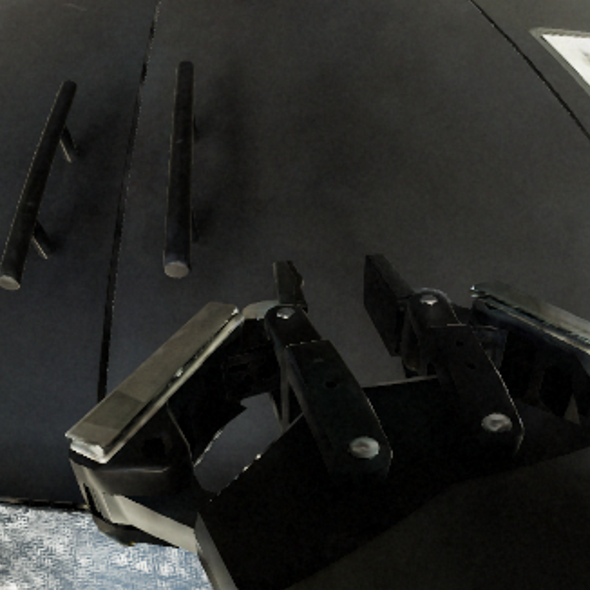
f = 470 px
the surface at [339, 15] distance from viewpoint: 359 mm
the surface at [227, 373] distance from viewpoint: 121 mm
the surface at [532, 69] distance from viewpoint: 322 mm
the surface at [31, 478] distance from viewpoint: 168 mm
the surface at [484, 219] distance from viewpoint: 240 mm
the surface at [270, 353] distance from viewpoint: 125 mm
